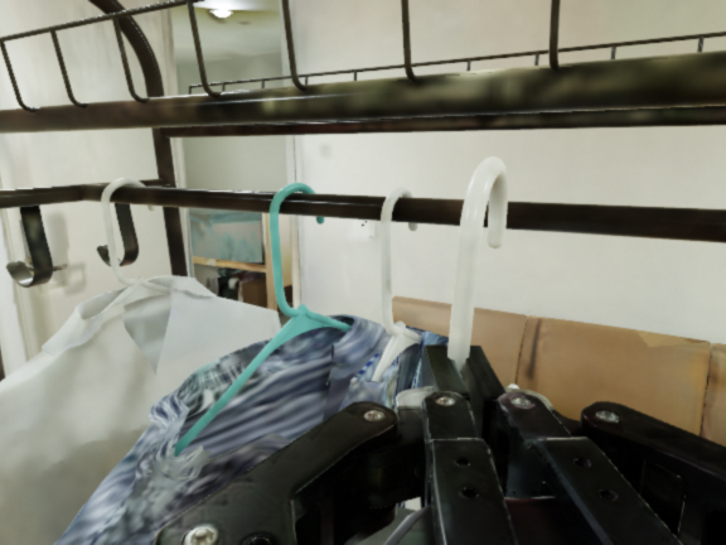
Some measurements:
Question: how far the clothes rack near (553, 104) from the teal clothes hanger near (300, 323)
Give it in cm.
Answer: 27.0

Question: how far the spot at pixel (705, 203) from the spot at pixel (369, 472)
Give it in cm.
Answer: 195.3

Question: how far the spot at pixel (632, 469) from the spot at pixel (204, 538)
Give it in cm.
Answer: 10.0

Question: how far the spot at pixel (599, 249) from the spot at pixel (582, 333)
Give it in cm.
Answer: 32.5

Question: What distance is the spot at pixel (632, 469) from the camera at, in cm?
Answer: 12.1

